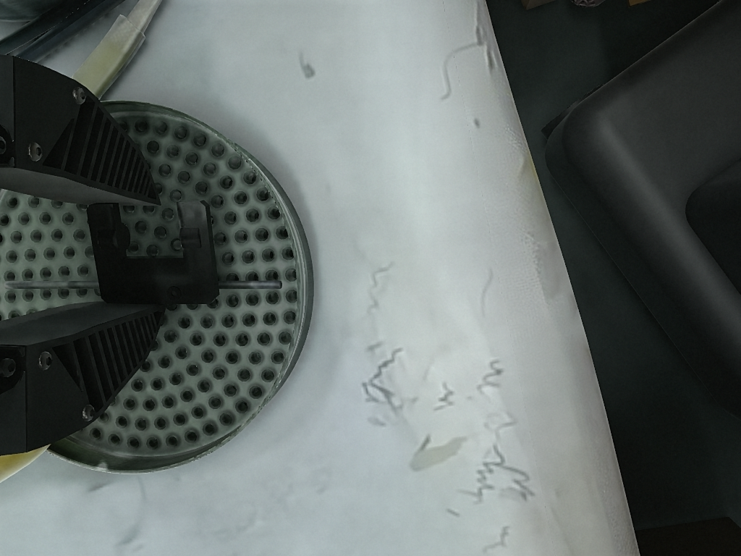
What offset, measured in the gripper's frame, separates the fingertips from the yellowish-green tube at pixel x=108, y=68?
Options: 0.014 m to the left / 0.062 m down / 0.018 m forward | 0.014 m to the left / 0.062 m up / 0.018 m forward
0.014 m to the left / 0.062 m up / 0.018 m forward
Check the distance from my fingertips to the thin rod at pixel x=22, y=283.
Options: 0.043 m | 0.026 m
0.043 m
